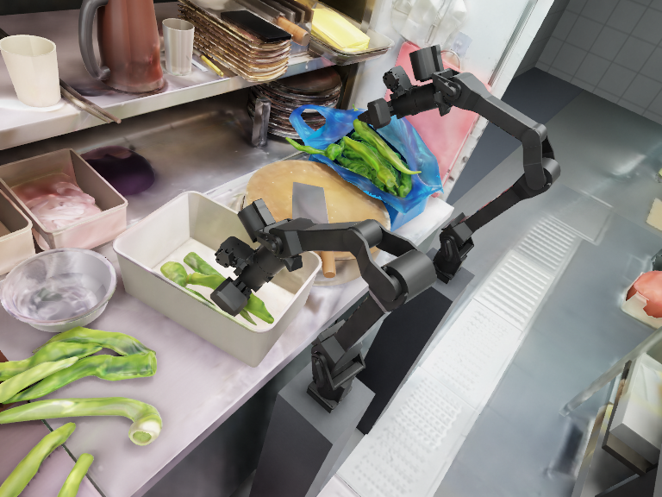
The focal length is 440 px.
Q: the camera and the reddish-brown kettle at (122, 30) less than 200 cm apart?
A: Yes
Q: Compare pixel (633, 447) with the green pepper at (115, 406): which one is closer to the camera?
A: The green pepper at (115, 406)
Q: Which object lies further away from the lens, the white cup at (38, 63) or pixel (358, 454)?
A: Pixel (358, 454)
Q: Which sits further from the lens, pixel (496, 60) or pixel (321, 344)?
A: Pixel (496, 60)
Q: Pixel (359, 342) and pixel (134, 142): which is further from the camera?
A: Pixel (134, 142)
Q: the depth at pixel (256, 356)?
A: 84.0 cm
